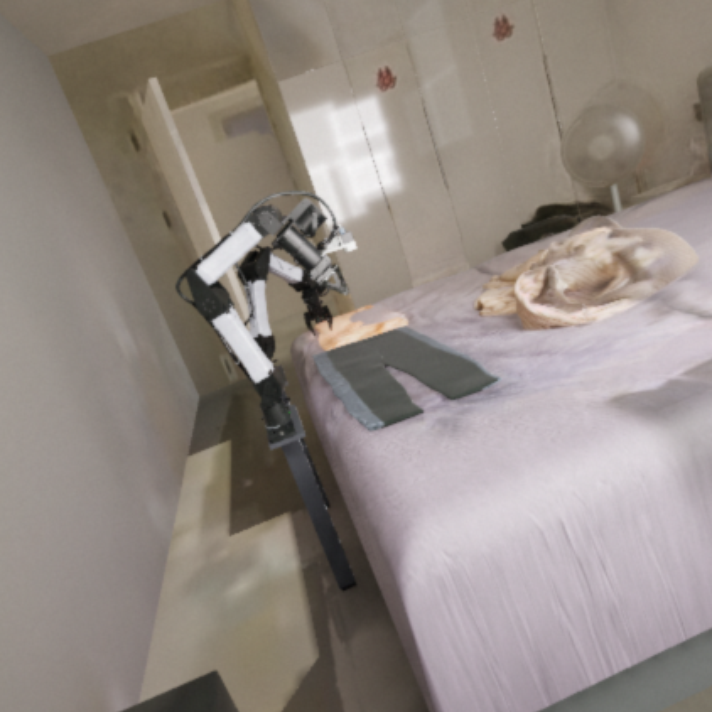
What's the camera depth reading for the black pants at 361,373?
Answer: Roughly 1.62 meters
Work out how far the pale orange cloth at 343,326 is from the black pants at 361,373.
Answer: Roughly 0.74 meters
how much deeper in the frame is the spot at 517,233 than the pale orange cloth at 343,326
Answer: Roughly 0.82 meters
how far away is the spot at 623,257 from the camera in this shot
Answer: Roughly 1.57 meters
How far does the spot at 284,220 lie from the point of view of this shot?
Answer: Roughly 1.27 meters
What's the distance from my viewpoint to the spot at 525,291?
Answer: Roughly 1.50 meters
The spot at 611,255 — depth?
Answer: Roughly 1.58 meters
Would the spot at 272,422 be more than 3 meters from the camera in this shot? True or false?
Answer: False
